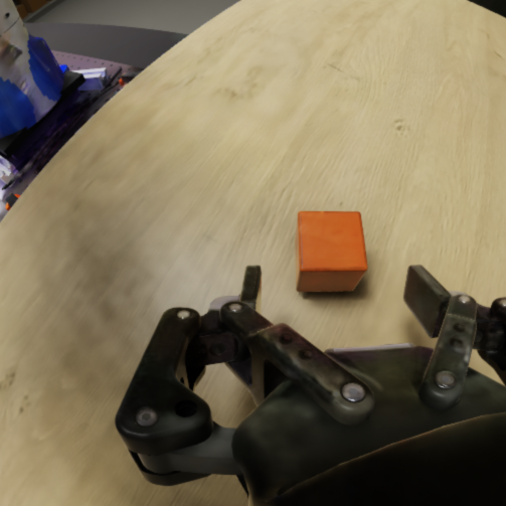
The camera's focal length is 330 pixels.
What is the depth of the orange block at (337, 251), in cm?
19.3
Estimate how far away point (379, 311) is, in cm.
20.4
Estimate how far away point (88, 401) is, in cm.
17.5
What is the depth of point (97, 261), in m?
0.225
